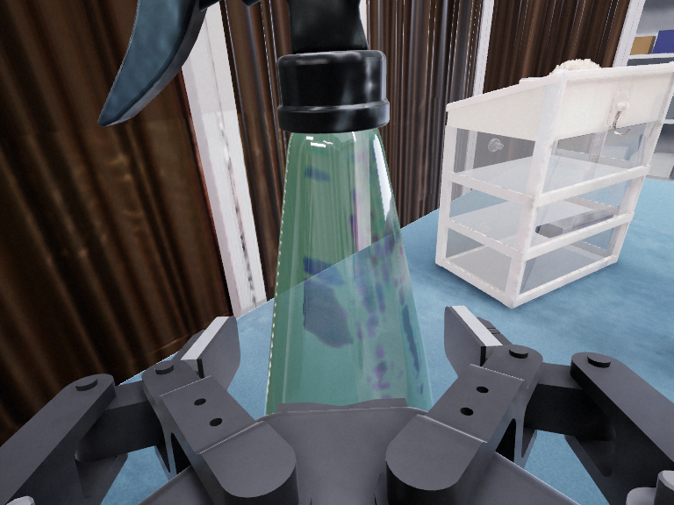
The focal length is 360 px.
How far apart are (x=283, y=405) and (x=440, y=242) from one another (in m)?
0.449

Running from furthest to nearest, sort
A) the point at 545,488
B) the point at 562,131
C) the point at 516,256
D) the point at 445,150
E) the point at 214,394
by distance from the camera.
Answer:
the point at 445,150 → the point at 516,256 → the point at 562,131 → the point at 214,394 → the point at 545,488

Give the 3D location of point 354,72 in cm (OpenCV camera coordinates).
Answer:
(0.4, -4.5, 9.0)

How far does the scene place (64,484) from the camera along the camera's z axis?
76 mm

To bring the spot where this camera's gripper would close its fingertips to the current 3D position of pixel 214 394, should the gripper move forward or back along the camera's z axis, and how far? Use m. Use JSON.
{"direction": "back", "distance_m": 0.072}

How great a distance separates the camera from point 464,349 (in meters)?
0.123

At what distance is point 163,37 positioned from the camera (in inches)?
3.69

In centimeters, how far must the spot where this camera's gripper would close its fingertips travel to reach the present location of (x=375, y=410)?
7.2

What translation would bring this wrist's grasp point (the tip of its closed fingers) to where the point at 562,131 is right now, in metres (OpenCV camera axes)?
(0.214, -0.148, 0.190)

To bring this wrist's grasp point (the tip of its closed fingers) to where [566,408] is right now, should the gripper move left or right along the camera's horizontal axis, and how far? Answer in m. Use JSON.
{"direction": "right", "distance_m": 0.059}

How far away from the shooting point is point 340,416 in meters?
0.080

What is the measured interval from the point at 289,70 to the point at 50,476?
10.5cm

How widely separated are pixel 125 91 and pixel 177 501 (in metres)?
0.101

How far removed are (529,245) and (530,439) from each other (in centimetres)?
33.6

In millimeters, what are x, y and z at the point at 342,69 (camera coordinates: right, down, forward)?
(1, -46, 89)

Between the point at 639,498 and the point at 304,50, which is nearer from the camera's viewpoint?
the point at 639,498

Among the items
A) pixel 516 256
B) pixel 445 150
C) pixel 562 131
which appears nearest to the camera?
pixel 562 131

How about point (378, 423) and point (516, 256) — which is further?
point (516, 256)

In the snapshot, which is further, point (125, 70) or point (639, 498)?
point (125, 70)

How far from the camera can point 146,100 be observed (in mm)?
107

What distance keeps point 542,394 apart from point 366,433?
0.174 feet

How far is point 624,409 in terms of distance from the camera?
0.076 m

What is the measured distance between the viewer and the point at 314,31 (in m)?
0.090

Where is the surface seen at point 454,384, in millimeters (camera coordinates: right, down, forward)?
(26, 29, 80)

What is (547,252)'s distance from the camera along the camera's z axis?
16.08 inches

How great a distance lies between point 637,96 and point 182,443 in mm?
508

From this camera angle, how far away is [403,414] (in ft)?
0.262
